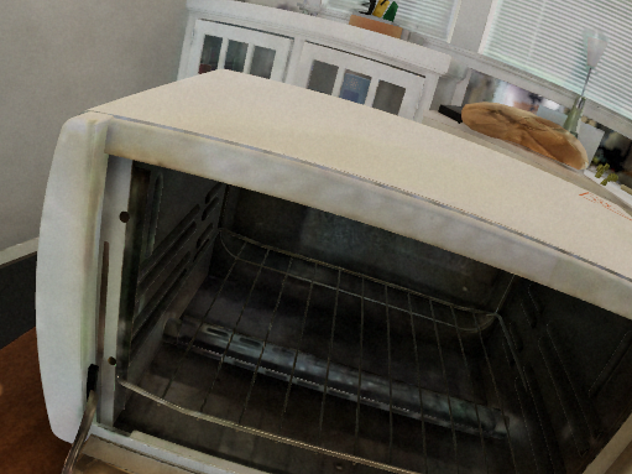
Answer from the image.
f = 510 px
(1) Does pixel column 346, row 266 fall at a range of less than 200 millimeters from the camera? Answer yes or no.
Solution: no
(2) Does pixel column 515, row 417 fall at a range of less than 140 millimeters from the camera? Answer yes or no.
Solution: no
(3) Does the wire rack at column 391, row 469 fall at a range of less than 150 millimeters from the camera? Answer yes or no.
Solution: no
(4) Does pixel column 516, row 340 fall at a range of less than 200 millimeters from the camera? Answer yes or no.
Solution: no
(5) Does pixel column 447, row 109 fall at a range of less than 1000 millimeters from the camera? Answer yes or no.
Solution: no
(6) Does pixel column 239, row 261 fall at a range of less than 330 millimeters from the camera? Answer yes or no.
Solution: no
